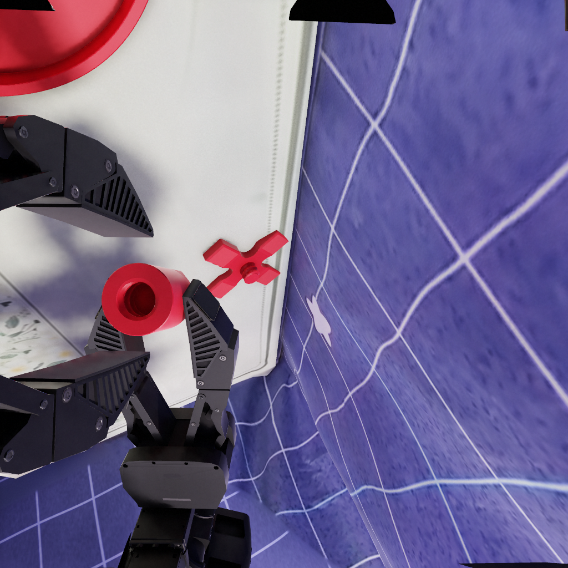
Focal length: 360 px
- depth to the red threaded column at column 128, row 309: 0.217 m
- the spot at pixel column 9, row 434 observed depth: 0.101 m
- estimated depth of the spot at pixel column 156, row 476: 0.272 m
